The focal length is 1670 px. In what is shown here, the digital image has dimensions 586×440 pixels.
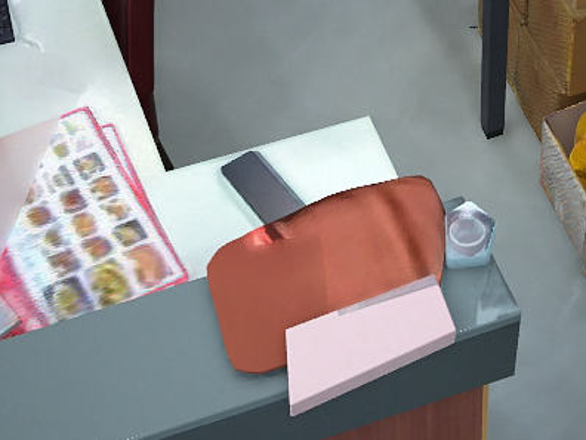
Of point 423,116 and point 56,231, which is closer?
point 56,231

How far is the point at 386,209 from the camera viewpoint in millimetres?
2308

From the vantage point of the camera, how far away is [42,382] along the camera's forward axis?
221.2 cm

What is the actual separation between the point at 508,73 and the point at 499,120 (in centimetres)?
16.2

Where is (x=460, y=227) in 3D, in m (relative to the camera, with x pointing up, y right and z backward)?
(-0.010, 0.227, -2.251)

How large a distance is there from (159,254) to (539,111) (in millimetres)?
1311

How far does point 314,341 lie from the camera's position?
2.17 m

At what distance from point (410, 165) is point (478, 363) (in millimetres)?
1487

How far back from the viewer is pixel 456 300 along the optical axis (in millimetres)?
2240

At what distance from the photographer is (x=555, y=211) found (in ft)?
11.95

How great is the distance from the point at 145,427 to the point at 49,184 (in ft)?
2.40

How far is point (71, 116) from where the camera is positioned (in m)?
2.86

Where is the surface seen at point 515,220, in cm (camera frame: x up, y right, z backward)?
(0.0, 48.8, -363.9)

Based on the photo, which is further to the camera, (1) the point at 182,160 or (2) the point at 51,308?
(1) the point at 182,160

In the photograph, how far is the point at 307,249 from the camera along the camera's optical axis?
2.27m

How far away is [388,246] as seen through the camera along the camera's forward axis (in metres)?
2.27

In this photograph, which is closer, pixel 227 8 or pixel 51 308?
pixel 51 308
